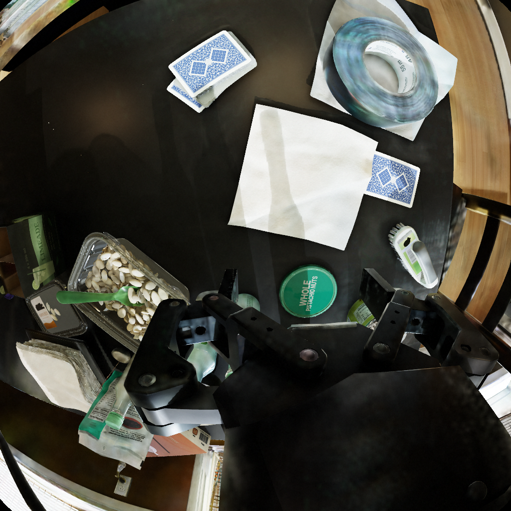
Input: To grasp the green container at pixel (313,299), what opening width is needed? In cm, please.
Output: 8.7 cm or so.
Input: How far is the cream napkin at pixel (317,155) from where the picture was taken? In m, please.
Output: 0.284 m from the camera.
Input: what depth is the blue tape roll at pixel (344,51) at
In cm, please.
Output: 19.8 cm.
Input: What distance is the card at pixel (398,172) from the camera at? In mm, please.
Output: It's roughly 290 mm from the lens.
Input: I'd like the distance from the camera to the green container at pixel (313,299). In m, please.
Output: It's roughly 0.353 m from the lens.
